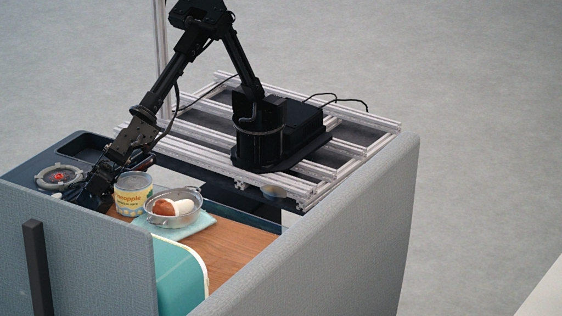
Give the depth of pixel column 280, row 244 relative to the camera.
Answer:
Approximately 157 cm
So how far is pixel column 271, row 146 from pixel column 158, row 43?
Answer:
Approximately 33 cm
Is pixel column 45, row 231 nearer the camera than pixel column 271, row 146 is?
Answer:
Yes
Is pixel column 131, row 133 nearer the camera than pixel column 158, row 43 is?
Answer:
Yes
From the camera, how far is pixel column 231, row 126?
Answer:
Approximately 244 cm
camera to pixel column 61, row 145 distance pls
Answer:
Approximately 219 cm
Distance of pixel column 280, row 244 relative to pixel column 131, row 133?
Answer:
Approximately 40 cm
